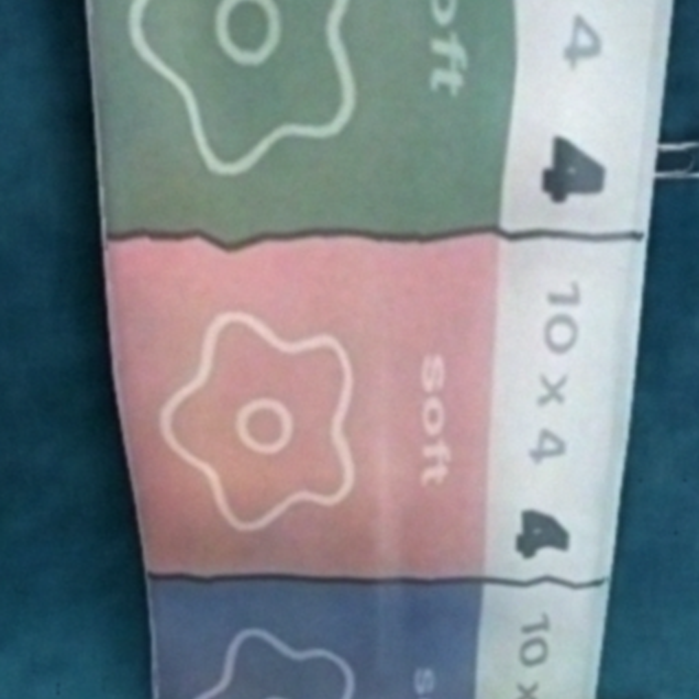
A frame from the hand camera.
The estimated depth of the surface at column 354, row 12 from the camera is 4.8 inches.
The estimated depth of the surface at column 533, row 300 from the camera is 5.1 inches.
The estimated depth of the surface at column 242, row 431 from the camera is 5.3 inches.
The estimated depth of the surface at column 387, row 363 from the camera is 5.2 inches.
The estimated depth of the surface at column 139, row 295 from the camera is 5.1 inches.
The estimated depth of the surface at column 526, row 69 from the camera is 4.8 inches.
